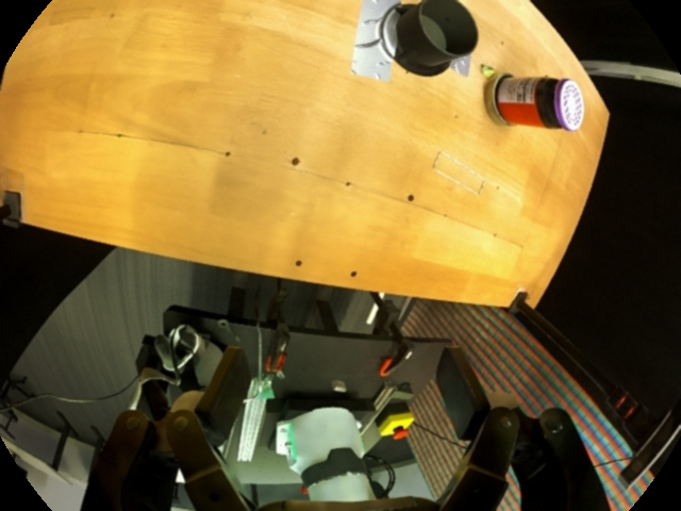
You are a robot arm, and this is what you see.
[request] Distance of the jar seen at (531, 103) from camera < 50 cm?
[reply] yep
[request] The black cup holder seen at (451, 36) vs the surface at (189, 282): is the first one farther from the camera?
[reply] nope
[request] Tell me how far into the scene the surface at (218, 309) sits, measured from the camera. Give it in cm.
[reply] 131.6
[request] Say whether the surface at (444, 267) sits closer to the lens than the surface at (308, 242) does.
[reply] nope
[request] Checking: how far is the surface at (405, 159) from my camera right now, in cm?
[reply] 31.7
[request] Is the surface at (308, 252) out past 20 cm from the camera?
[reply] yep
